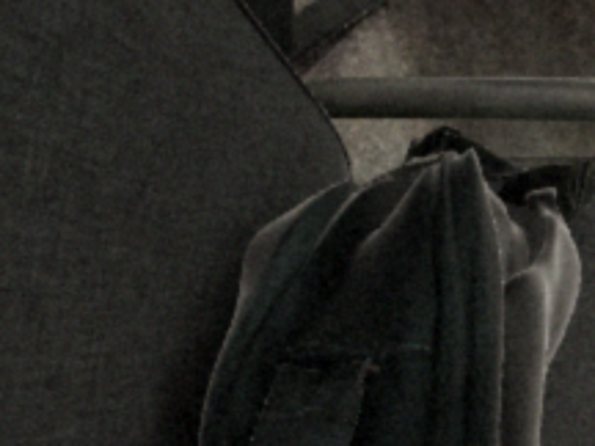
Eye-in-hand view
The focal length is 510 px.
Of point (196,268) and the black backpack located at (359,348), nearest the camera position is the black backpack located at (359,348).
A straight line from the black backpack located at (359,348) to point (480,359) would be 38 millimeters long.
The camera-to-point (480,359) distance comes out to 152 millimeters.
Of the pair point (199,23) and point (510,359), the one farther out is point (199,23).
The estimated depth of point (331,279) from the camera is 201 millimeters.
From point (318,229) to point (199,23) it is 96 millimeters.
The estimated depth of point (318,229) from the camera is 209 millimeters.
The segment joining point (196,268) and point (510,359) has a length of 133 millimeters.
